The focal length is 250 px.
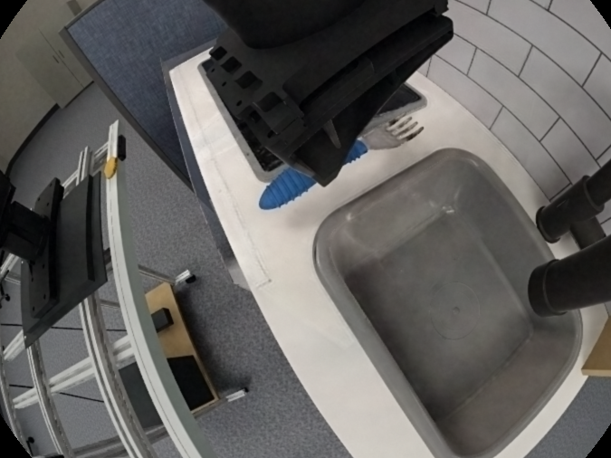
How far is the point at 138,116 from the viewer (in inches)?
16.52

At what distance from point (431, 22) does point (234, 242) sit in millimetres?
187

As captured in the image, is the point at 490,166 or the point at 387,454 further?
the point at 490,166

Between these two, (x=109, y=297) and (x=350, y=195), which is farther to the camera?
(x=109, y=297)

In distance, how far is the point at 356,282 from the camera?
226 mm

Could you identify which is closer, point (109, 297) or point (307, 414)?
point (307, 414)

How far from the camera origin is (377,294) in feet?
0.720

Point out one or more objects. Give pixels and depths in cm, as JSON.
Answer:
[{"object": "blue handled fork", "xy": [377, 138], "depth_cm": 17.6}]

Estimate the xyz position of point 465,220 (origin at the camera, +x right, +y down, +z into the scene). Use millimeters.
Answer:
(172, -9, 230)

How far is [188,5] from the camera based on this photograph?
28.5cm

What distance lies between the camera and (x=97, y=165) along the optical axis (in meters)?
0.305

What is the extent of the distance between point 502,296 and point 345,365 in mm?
189

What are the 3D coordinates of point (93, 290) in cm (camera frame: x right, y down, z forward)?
(-21.3, 6.2, 18.1)

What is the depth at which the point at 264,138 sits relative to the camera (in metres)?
0.084

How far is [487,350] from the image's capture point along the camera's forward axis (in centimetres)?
18.0

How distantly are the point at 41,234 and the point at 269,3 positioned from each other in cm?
34.9

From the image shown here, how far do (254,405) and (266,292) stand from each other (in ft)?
2.453

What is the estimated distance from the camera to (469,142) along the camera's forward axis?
0.641 feet
